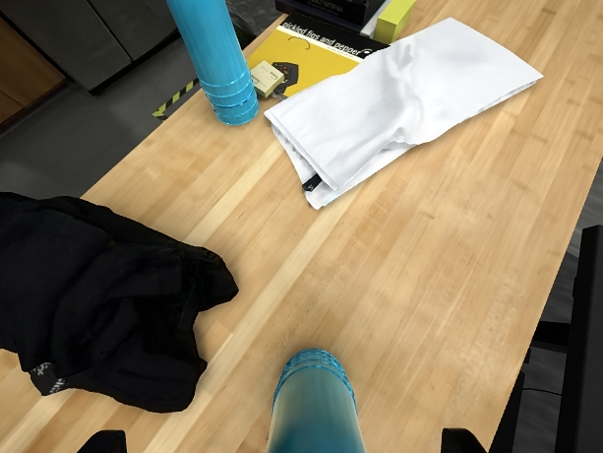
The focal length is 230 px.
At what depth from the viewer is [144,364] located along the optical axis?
0.717ft

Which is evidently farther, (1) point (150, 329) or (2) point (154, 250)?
(1) point (150, 329)

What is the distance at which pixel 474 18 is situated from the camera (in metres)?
0.427

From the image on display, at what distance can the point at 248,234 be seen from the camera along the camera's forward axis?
1.021 ft

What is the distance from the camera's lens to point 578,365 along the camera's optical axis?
0.302 metres

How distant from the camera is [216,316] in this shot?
28.0 centimetres

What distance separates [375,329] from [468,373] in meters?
0.109

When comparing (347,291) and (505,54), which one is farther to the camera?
(505,54)

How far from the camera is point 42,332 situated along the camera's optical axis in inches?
7.11

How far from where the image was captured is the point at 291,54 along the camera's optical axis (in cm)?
39.5

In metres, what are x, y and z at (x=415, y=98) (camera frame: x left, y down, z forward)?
(-0.159, -0.177, 0.311)

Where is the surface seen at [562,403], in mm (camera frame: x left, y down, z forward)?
(-352, 239, 302)

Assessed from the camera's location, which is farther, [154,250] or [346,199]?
[346,199]

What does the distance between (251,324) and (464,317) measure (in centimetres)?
25.7

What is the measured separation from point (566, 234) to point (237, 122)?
1.613ft

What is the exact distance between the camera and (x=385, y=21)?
383 mm

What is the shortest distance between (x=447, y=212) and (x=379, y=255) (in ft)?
0.380
